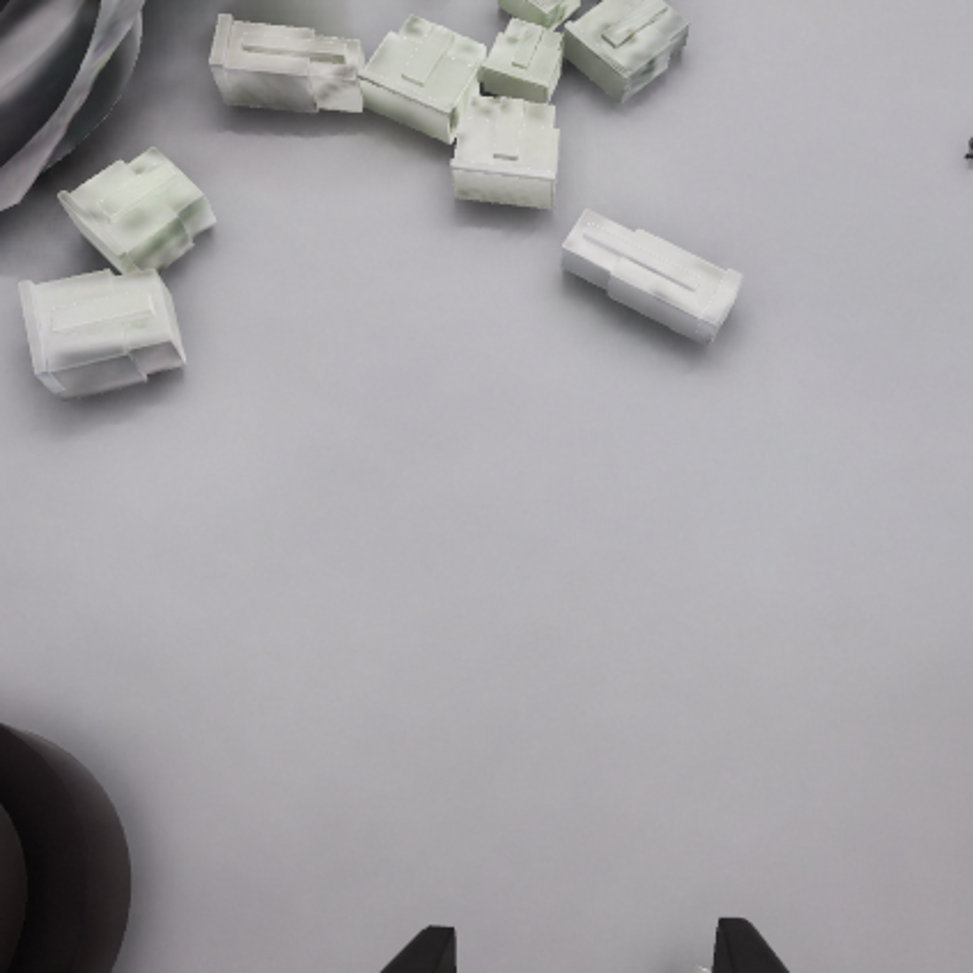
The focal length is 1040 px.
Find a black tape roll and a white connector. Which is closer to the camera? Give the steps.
Black tape roll: at (79, 903), depth: about 15.5 cm
White connector: at (159, 214), depth: about 20.1 cm
Compare the depths: 15.5 < 20.1
Closer to the camera: black tape roll
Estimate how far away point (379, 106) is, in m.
0.22
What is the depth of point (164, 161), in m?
0.21
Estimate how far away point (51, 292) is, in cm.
19.3
